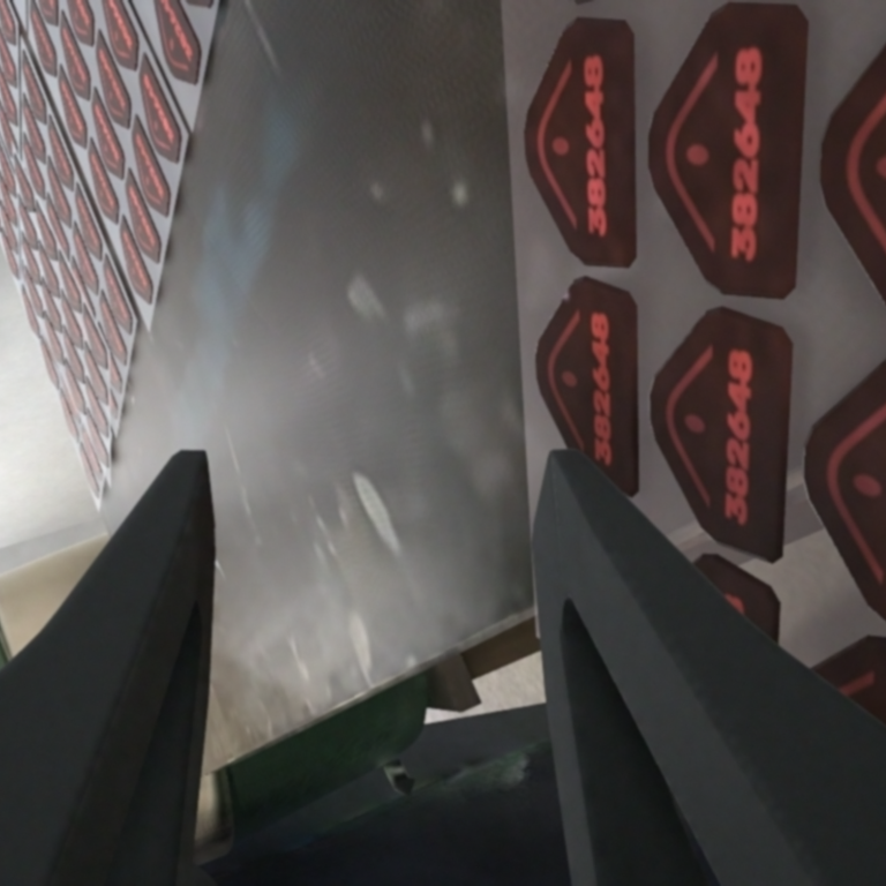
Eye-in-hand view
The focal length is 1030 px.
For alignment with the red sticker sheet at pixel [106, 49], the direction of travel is left.
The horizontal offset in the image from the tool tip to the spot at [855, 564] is 6.5 cm right.
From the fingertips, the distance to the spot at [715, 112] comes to 7.3 cm.
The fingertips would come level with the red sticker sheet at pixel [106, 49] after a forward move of 29.2 cm.
